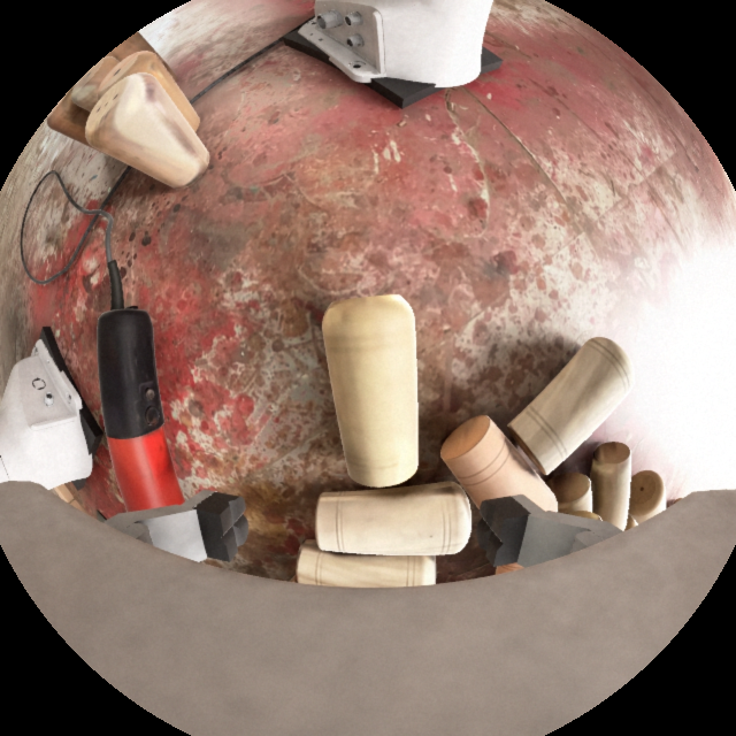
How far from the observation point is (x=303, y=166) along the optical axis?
204 mm

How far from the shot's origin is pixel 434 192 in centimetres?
20.7

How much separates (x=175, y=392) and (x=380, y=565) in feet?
0.84

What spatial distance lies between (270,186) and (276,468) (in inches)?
10.33

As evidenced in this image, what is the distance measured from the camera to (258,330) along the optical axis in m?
0.23

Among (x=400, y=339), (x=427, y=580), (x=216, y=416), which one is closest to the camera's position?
(x=400, y=339)

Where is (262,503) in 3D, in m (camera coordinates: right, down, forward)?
(-0.109, 0.140, 0.254)

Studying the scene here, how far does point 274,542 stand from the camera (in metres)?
0.26

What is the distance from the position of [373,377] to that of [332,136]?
22.6 centimetres

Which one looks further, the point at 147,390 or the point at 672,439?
the point at 672,439

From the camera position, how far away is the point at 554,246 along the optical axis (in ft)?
0.69

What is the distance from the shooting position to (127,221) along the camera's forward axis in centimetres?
20.8

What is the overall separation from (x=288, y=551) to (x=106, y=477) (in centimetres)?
29.3

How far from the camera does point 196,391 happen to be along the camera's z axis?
0.775 ft

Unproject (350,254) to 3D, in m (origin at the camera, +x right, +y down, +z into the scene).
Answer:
(-0.015, -0.093, 0.217)

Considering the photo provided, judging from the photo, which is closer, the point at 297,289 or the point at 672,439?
the point at 297,289

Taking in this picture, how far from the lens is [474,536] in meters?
0.26

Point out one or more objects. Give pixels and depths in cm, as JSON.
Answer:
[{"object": "angle grinder", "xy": [117, 337], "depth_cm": 17.4}, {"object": "wooden leg", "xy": [558, 430], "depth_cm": 18.1}, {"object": "dark grey power cord", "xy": [108, 232], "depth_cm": 16.1}]
